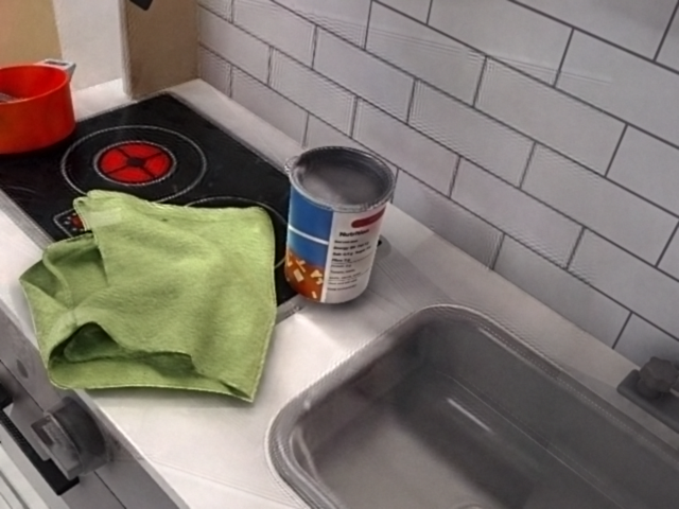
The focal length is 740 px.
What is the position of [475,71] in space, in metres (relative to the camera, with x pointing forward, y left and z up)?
(0.481, -0.088, 0.118)

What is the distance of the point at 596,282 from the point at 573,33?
0.16 m

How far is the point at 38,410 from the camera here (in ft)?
1.74

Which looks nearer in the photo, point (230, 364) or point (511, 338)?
point (230, 364)

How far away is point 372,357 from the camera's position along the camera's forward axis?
460 millimetres

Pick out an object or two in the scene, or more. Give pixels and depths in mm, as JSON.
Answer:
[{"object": "tap knob", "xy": [654, 375], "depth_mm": 444}, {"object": "green cloth", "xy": [178, 281], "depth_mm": 461}]

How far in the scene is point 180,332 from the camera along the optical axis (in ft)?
1.40

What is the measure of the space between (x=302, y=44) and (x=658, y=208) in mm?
297

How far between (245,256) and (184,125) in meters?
0.18

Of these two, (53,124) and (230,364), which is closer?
(230,364)

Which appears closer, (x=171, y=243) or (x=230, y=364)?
(x=230, y=364)

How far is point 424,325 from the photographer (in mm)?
489

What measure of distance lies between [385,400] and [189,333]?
0.14 meters

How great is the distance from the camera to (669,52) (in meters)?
0.39

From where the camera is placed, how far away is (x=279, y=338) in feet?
1.53

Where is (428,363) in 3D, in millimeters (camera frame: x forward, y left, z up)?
(515, -61, -75)

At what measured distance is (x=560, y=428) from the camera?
47.4 cm

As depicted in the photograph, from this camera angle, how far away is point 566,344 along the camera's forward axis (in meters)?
0.49
